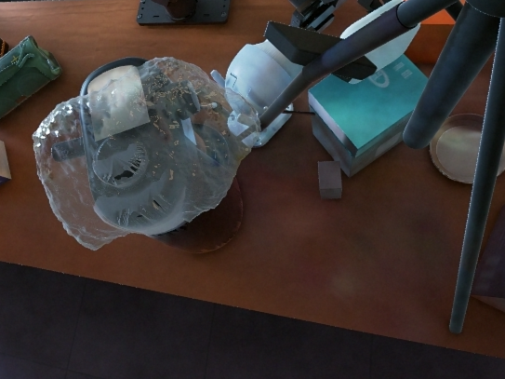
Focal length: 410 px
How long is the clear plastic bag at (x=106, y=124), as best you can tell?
26.9 cm
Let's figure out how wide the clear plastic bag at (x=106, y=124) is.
18.5 cm
